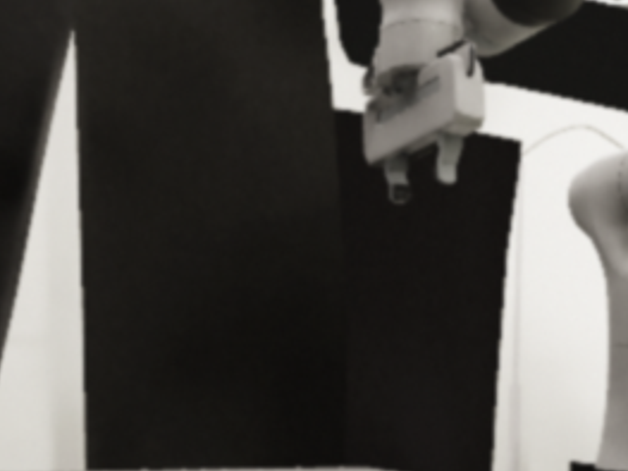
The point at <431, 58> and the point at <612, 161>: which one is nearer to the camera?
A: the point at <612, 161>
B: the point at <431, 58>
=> B: the point at <431, 58>
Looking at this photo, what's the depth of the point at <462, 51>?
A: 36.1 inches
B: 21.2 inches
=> A: 36.1 inches
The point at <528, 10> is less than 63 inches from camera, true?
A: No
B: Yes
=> B: Yes
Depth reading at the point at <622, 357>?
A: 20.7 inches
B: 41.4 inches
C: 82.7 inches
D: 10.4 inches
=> B: 41.4 inches
